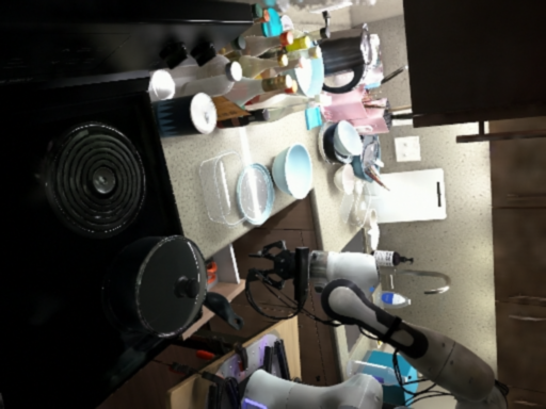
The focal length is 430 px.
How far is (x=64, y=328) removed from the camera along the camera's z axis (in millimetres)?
752

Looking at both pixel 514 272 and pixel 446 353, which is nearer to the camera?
pixel 446 353

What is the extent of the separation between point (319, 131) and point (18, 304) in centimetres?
128.3

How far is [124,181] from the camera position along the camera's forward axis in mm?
848

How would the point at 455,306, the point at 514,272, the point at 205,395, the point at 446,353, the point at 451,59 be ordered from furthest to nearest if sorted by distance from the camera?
the point at 455,306 > the point at 514,272 > the point at 205,395 > the point at 446,353 > the point at 451,59

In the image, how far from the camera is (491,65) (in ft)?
1.937

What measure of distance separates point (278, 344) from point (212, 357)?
0.782 ft

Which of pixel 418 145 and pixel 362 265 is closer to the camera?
pixel 362 265

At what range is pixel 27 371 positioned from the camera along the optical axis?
69.6cm

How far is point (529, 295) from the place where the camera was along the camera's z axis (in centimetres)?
171.9

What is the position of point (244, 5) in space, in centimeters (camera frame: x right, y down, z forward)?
(-4.7, -32.8, 71.7)

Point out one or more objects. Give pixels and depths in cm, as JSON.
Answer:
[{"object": "clear rectangular container", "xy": [235, 217], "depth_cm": 119.5}, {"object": "pot", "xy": [123, 299], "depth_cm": 77.9}, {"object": "glass lid", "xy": [162, 268], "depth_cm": 79.5}]

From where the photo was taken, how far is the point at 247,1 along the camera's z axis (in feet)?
3.365

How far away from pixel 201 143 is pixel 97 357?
22.22 inches

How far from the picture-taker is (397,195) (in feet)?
6.963

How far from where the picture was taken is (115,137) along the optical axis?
0.847 meters

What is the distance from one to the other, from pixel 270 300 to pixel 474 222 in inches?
40.39

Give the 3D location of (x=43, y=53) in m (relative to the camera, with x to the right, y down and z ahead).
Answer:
(-0.259, -0.170, 0.489)
